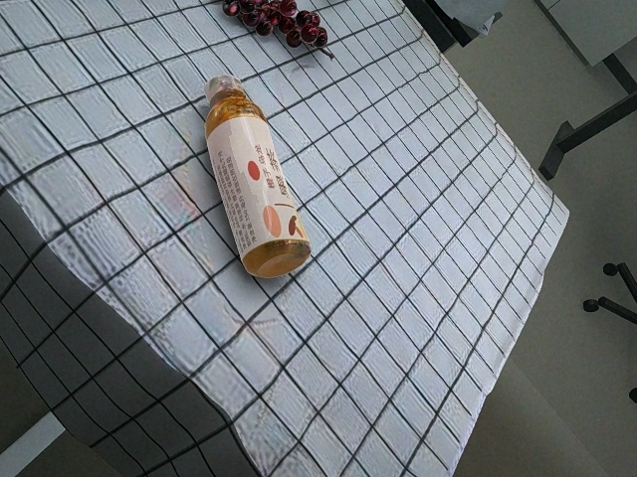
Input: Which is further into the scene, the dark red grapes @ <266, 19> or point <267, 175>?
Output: The dark red grapes @ <266, 19>
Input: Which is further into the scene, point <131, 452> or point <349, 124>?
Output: Point <349, 124>
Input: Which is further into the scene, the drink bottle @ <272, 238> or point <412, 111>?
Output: Point <412, 111>
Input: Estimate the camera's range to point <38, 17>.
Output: 533 millimetres
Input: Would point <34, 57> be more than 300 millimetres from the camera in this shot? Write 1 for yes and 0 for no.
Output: 1
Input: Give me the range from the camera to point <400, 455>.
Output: 567 millimetres
